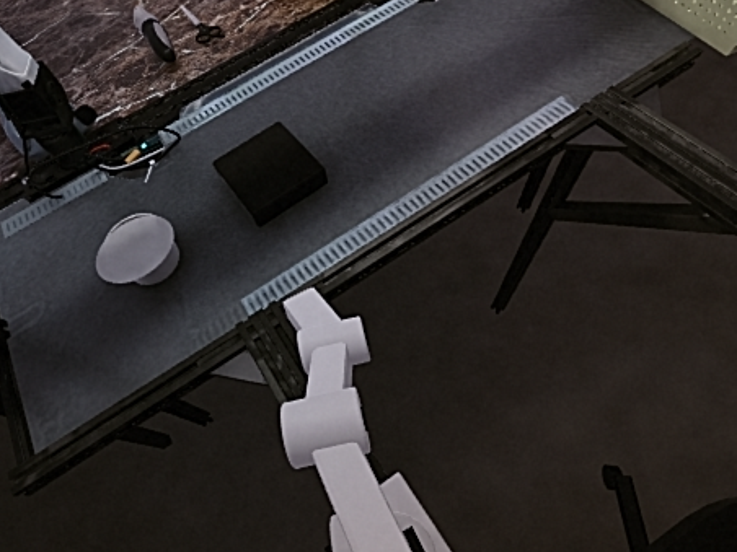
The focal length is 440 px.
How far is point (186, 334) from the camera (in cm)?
57.8
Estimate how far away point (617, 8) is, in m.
0.72
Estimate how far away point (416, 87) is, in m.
0.71
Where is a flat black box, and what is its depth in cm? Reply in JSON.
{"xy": [253, 173], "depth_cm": 63.7}
